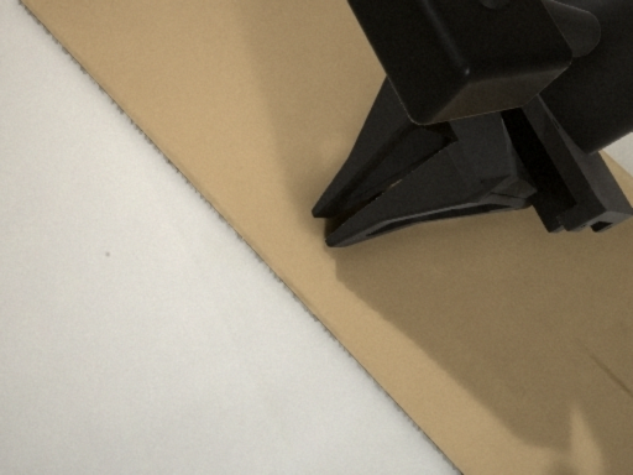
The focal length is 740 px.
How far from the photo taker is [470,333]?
0.974 feet

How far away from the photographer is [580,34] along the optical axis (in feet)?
0.690

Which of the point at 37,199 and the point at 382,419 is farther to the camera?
the point at 37,199

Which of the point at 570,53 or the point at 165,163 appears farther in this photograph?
the point at 165,163

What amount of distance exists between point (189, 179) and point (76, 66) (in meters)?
0.078

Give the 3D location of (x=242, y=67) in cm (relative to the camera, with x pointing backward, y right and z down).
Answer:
(-32.9, -3.3, -7.6)

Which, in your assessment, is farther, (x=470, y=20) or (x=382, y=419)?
(x=382, y=419)

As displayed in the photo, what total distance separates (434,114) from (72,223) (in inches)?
7.73

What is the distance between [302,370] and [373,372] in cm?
2.9

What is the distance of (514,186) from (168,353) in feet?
0.496

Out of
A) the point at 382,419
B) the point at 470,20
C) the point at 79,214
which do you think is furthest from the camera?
the point at 79,214

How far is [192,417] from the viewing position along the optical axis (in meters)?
0.294

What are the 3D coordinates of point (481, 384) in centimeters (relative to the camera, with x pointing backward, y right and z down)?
(-29.2, 6.5, 5.8)

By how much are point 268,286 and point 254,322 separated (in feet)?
0.052

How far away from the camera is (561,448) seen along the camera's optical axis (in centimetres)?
28.5

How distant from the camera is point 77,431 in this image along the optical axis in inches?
11.55

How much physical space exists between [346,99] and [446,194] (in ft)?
0.318

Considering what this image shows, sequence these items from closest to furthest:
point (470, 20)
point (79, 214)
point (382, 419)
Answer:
point (470, 20), point (382, 419), point (79, 214)

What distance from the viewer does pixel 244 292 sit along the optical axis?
0.306 metres

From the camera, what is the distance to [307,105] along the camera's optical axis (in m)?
0.324

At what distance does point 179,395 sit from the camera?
296 mm

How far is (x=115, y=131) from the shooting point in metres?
0.326

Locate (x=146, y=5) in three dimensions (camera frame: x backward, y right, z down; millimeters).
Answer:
(-338, -78, -106)
